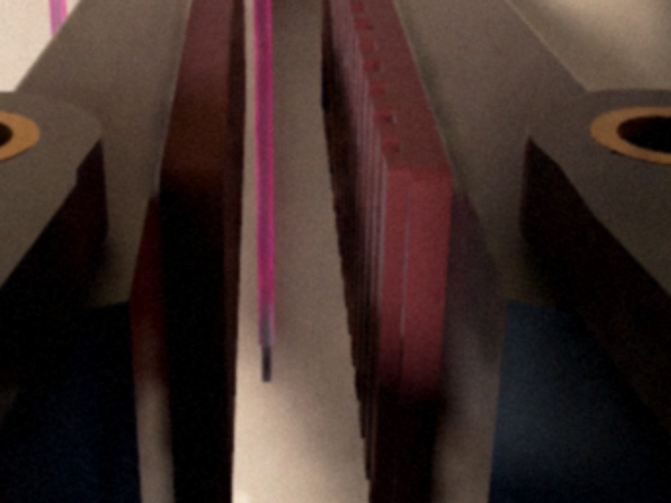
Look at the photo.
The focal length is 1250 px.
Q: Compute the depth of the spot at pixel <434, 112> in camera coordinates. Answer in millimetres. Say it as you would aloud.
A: Sixty-five millimetres
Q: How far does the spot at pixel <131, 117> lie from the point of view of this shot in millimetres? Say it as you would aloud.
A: Sixty-two millimetres
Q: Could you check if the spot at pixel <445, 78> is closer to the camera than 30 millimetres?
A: No
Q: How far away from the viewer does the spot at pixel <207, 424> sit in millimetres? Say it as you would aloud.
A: Sixty-four millimetres
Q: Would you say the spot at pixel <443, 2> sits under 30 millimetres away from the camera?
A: No
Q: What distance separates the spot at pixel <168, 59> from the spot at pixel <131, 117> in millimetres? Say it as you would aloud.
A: Ten millimetres
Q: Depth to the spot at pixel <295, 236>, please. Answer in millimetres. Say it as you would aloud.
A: One hundred fifty-eight millimetres
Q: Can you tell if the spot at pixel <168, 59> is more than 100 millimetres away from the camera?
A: No
